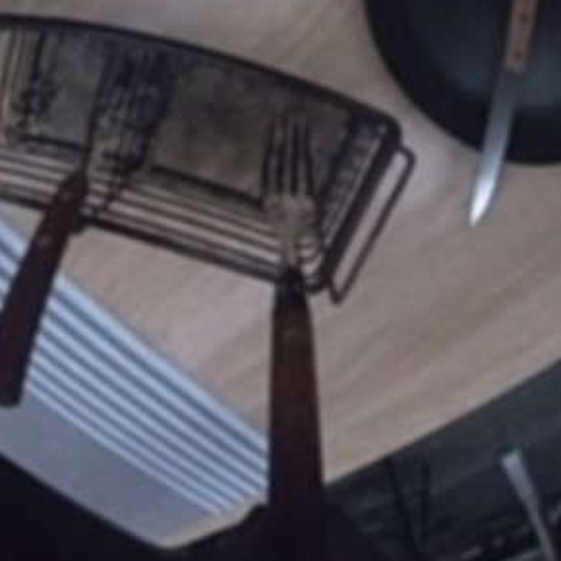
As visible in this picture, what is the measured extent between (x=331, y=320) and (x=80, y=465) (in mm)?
350

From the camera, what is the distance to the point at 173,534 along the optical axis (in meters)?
0.511

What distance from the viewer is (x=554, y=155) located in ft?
0.795

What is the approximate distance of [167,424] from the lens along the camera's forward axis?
0.399 metres

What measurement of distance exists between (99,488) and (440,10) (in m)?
0.588

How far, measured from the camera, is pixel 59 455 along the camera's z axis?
0.431 meters

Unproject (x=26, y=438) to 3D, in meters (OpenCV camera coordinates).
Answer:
(-0.304, 0.172, 0.419)

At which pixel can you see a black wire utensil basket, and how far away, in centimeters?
(14,20), 12.3 centimeters

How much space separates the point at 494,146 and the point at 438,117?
40 mm

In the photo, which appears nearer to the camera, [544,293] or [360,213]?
[360,213]

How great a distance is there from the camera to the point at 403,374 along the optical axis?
14.36 inches

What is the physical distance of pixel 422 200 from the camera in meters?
0.291

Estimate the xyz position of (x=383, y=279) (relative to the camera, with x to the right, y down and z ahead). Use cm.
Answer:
(7.9, -0.2, 32.2)

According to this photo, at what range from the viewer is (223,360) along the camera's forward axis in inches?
14.22

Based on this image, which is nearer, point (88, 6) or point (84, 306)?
point (88, 6)

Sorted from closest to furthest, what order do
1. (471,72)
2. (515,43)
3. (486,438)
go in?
1. (515,43)
2. (471,72)
3. (486,438)

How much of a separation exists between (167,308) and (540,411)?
133.3cm

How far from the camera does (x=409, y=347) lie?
13.80 inches
